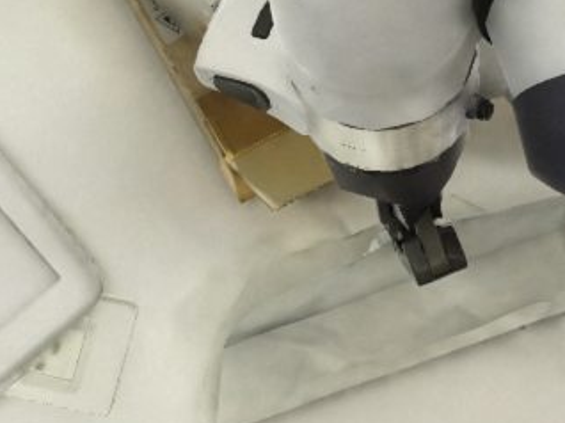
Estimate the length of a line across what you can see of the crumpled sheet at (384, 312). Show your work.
Physical span ≈ 9.0 cm
Opposite edges: (356, 232), (404, 367)
Span in pixels = sqrt((404 - 356)^2 + (367 - 232)^2) = 143 px
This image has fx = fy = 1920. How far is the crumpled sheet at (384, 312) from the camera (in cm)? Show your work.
Depth = focal length * physical span / span in pixels = 1920 * 9.0 / 143 = 120.8 cm
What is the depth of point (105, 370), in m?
1.141
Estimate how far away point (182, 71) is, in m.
1.151
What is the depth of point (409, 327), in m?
1.113
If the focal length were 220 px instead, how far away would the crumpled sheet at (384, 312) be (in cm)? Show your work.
Depth = focal length * physical span / span in pixels = 220 * 9.0 / 143 = 13.8 cm
